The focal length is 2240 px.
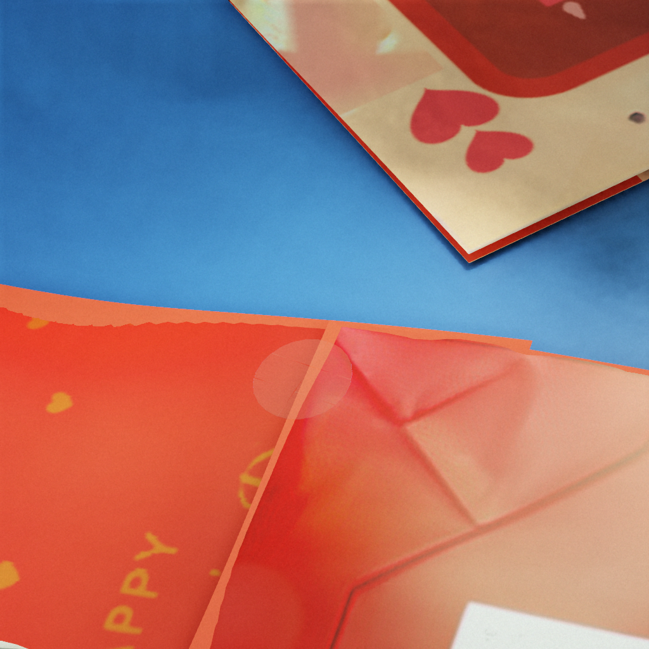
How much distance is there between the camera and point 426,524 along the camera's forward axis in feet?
1.607

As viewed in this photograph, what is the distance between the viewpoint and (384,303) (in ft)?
1.847

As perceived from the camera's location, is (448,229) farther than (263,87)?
No

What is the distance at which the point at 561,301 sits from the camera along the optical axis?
55.5 centimetres

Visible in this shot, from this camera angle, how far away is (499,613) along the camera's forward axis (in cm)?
47.2

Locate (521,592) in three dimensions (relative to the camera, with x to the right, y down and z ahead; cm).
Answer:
(4.2, 5.7, 47.5)

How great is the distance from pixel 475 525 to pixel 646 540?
3.7cm

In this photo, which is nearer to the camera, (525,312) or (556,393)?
(556,393)

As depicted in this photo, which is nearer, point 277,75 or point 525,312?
point 525,312

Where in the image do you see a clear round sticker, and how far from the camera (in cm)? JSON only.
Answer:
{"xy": [312, 386], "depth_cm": 51.9}

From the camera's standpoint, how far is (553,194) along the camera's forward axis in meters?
0.576

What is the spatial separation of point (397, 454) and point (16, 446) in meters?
0.096

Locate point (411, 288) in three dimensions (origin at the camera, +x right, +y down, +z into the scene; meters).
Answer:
(0.022, -0.009, 0.565)

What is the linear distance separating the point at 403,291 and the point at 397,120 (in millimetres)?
62

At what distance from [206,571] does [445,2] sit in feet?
0.695

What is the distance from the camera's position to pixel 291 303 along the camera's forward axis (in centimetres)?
56.7

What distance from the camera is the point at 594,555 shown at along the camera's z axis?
478 mm

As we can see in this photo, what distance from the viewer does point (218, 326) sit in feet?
1.806
